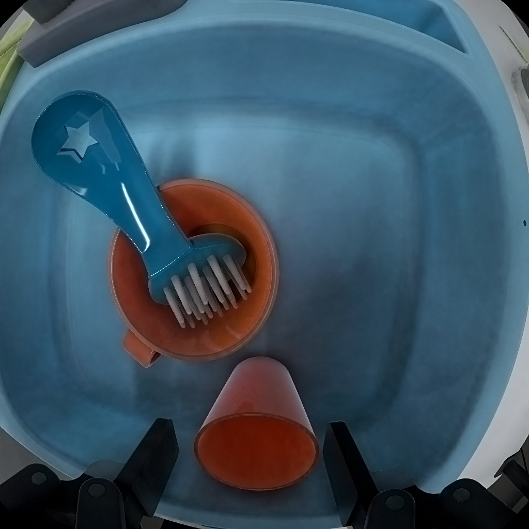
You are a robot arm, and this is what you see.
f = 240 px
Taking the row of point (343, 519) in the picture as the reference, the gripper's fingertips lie above it.
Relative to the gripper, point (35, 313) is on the left.
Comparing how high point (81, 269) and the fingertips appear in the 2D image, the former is higher.
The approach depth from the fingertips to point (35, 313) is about 0.4 inches.
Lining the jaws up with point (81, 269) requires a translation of 3.9 inches left and 2.5 inches up.
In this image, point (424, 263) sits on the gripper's right.
